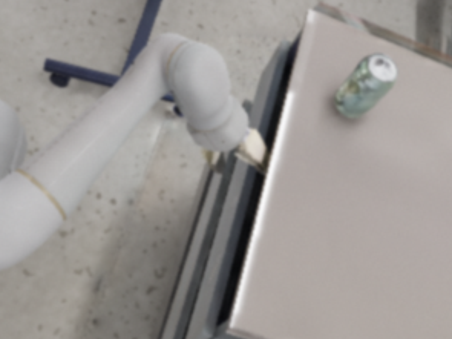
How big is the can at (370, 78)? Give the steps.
True size ≈ 12.8 cm
Endpoints: (338, 111), (392, 58)
Apparent size = √((392 - 338)² + (111 - 58)²) = 76 px
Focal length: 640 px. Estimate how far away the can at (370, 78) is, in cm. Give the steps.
Distance = focal length × true size / apparent size = 640 × 12.8 / 76 = 107.8 cm
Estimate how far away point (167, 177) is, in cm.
190.9
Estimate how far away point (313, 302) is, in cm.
94.4
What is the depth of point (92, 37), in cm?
204.7
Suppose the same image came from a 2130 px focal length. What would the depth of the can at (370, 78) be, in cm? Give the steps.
Distance = focal length × true size / apparent size = 2130 × 12.8 / 76 = 358.7 cm
